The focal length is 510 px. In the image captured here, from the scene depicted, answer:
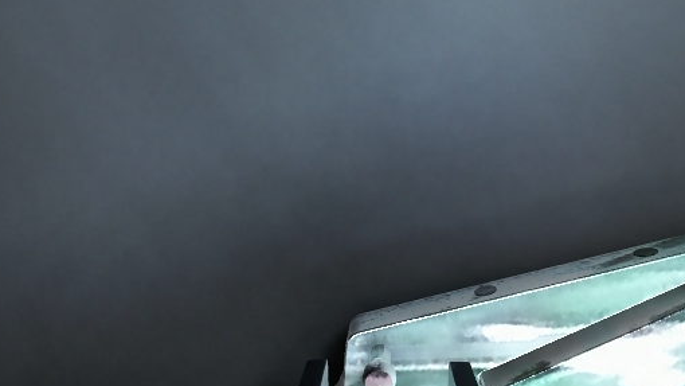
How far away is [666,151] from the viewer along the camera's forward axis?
20.0cm

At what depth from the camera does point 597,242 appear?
20.8 centimetres

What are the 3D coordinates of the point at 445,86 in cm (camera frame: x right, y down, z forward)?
(4.2, -4.3, 20.5)

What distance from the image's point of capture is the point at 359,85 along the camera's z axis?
208 mm

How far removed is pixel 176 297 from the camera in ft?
0.748

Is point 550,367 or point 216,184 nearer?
point 550,367

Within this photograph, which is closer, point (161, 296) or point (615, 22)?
point (615, 22)

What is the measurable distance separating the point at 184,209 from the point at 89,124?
0.169 feet

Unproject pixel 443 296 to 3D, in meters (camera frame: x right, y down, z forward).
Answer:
(0.043, 0.044, 0.212)

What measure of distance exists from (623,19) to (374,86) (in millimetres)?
103

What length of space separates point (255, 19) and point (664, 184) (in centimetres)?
18.1

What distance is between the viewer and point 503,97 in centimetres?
20.3

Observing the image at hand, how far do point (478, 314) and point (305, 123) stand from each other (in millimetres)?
103

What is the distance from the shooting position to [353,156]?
0.696 feet

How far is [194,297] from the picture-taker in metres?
0.227

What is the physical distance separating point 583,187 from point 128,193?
191mm

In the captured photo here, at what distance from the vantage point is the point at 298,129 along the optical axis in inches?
8.38

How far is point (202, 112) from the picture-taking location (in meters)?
0.215

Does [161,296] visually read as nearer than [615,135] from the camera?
No

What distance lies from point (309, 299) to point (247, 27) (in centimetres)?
11.5

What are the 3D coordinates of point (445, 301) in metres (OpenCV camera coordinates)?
(0.042, 0.044, 0.206)
